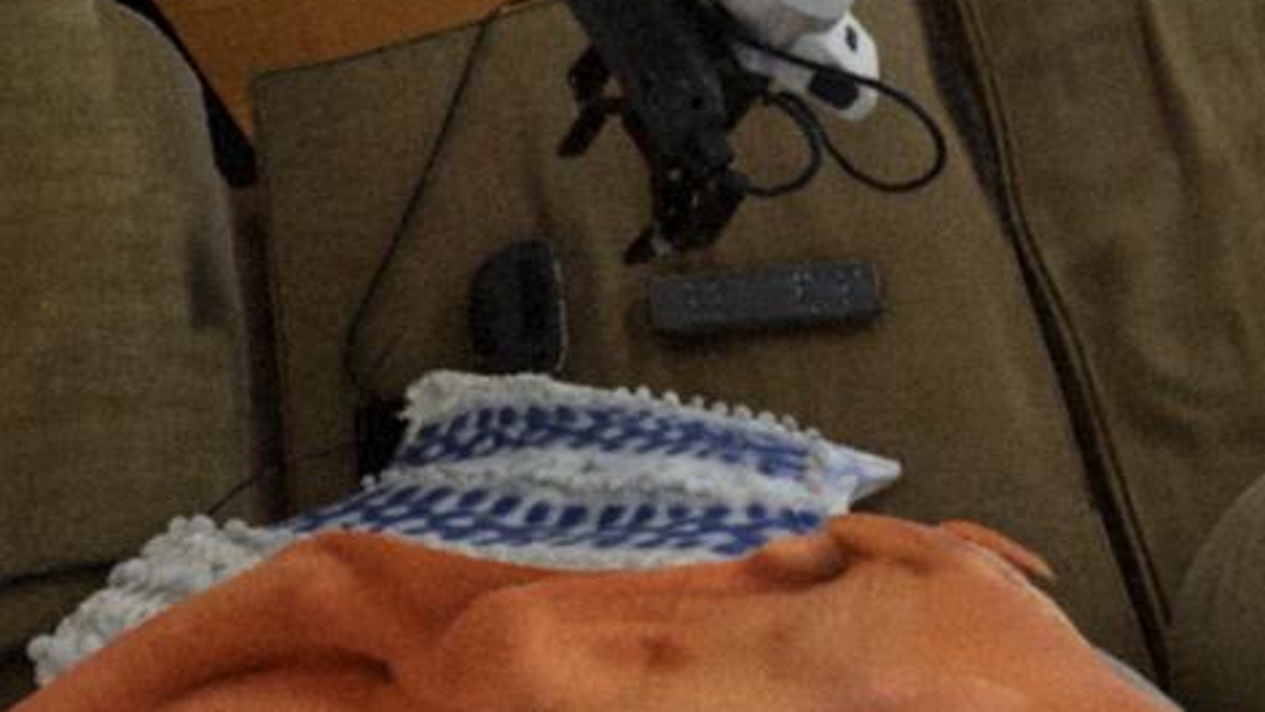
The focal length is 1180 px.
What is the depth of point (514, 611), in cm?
42.5
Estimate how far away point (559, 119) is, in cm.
96.1
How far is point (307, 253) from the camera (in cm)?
94.8
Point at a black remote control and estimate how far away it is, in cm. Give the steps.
Position in the image: (718, 304)
Opposite edges: (647, 307), (878, 288)
Apparent size = sqrt((878 - 647)^2 + (307 - 288)^2) = 232 px
Real size ≈ 18.0 cm
Distance from the camera = focal length * real size / apparent size = 1180 * 18.0 / 232 = 91.6 cm
